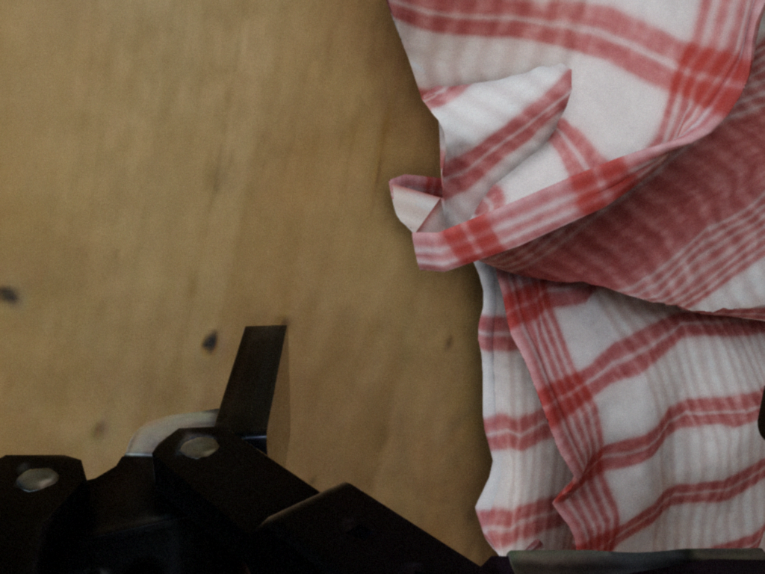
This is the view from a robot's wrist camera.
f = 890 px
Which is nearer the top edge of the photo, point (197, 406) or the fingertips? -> The fingertips.
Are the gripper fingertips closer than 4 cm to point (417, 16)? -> Nope.
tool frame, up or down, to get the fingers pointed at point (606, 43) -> Up.
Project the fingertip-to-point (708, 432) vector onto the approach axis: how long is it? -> 6.4 cm.
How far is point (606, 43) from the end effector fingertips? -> 6.4 cm.
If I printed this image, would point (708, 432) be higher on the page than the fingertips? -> Nope.
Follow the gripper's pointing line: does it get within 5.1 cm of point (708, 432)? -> Nope.
